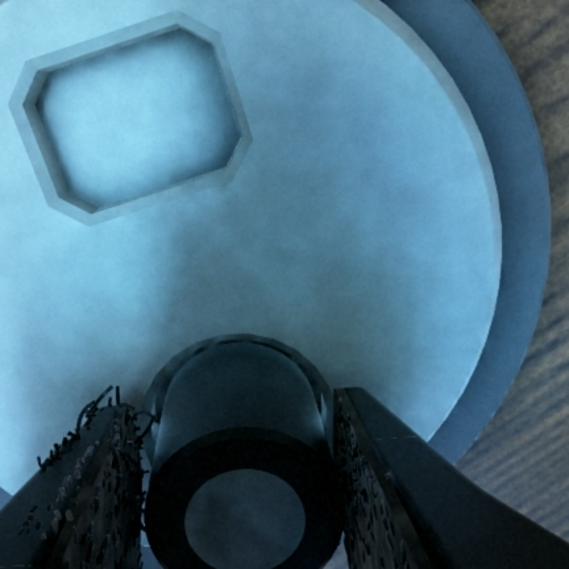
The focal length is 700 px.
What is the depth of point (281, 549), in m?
0.090
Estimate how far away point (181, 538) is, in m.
0.089
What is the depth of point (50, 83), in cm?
10.5
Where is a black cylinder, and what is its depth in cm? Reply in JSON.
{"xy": [248, 498], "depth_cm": 8.8}
